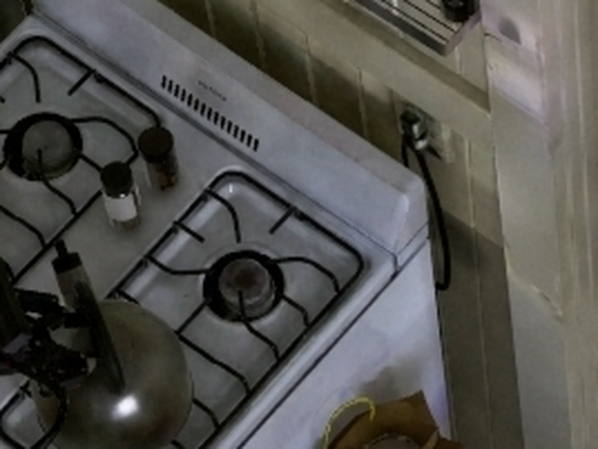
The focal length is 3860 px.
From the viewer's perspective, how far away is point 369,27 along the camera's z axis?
4.56 metres

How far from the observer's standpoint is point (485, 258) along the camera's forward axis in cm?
489.3

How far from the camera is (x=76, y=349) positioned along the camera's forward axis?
4.51 meters

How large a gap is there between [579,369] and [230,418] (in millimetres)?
560

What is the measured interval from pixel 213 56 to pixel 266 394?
1.424ft

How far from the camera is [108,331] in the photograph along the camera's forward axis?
441.8 centimetres

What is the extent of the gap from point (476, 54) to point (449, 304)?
2.382 ft

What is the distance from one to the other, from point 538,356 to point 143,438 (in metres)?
0.65

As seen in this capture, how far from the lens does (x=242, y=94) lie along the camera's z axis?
4750mm

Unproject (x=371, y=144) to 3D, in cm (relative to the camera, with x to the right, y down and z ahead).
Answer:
(9.1, -10.1, 486.2)

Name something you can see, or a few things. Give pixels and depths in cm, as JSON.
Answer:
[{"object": "kettle", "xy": [134, 407], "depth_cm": 450.1}]

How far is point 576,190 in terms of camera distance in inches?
179.93

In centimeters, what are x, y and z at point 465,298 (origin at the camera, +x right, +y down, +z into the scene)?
(21.7, 9.6, 504.5)

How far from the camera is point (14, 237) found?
4.81 m

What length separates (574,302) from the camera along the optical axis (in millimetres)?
4809
